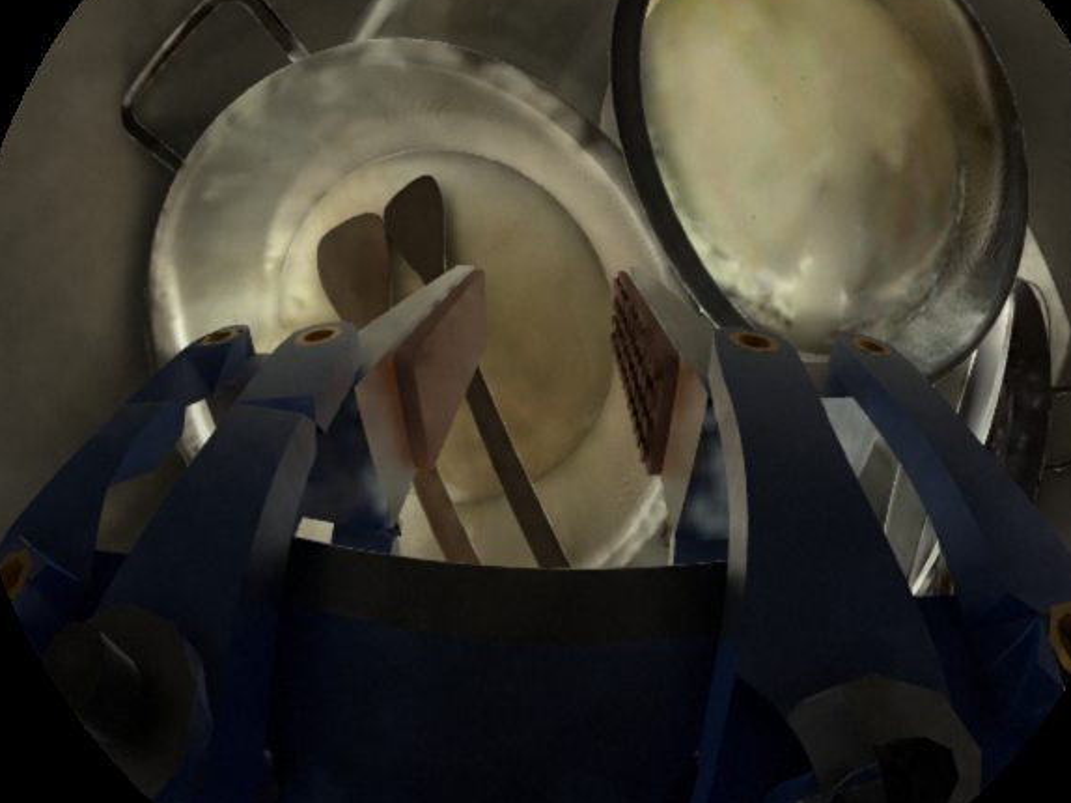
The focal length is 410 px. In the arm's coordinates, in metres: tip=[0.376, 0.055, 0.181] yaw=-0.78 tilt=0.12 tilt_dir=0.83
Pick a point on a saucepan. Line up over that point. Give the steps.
Saucepan: pixel (900, 144)
Where the gripper would land: (558, 269)
Offset right in the picture ≈ 0.169 m
Offset up in the picture ≈ 0.083 m
Picture right, in the arm's axes = (cos(yaw), sin(yaw)) = (cos(-0.78), sin(-0.78)) = (0.711, -0.703)
Picture up, in the arm's axes = (-sin(yaw), cos(yaw)) = (0.703, 0.711)
Move = offset right × picture right + offset up × picture up = 0.169 × (0.711, -0.703) + 0.083 × (0.703, 0.711) = (0.179, -0.060) m
Goal = tip + move = (0.376, 0.055) + (0.179, -0.060) = (0.555, -0.005) m
Distance to move = √(0.179² + (-0.060)²) = 0.189 m
Already lined up (within 0.02 m)? 0.189 ≥ 0.02, so no
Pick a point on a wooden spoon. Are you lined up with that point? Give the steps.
Wooden spoon: pixel (528, 521)
Where the gripper would land: (558, 269)
Offset right in the picture ≈ -0.010 m
Offset up in the picture ≈ -0.100 m
Picture right, in the arm's axes = (cos(yaw), sin(yaw)) = (cos(-0.78), sin(-0.78)) = (0.711, -0.703)
Picture up, in the arm's axes = (-sin(yaw), cos(yaw)) = (0.703, 0.711)
Move = offset right × picture right + offset up × picture up = -0.010 × (0.711, -0.703) + (-0.100) × (0.703, 0.711) = (-0.077, -0.064) m
Goal = tip + move = (0.376, 0.055) + (-0.077, -0.064) = (0.299, -0.009) m
Distance to move = √((-0.077)² + (-0.064)²) = 0.100 m
Lined up (within 0.02 m)? 0.100 ≥ 0.02, so no
